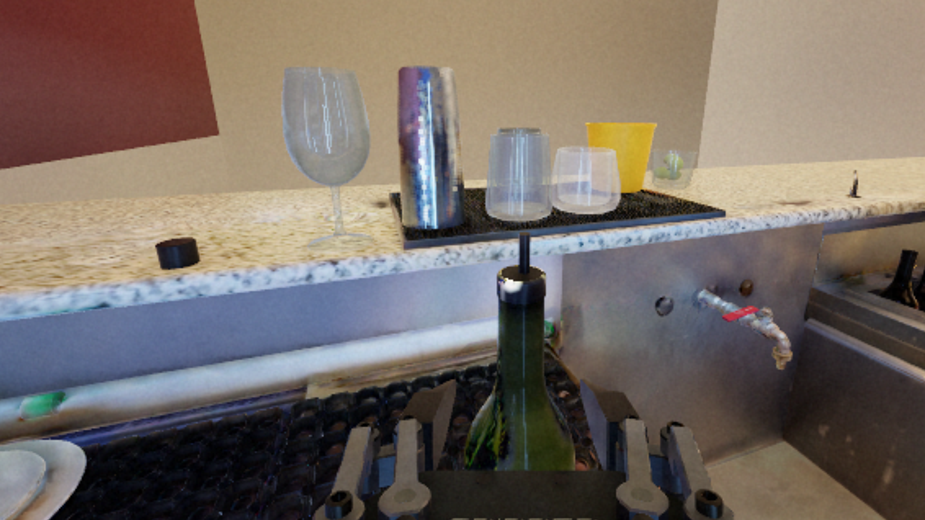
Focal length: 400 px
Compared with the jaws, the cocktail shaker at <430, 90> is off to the left.
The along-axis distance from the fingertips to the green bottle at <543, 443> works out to 2.8 cm.
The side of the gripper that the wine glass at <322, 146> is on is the left.
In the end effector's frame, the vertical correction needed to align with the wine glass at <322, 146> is 15.2 cm up.
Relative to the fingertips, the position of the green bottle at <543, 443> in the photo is lower.
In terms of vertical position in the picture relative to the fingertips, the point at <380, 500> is further down.
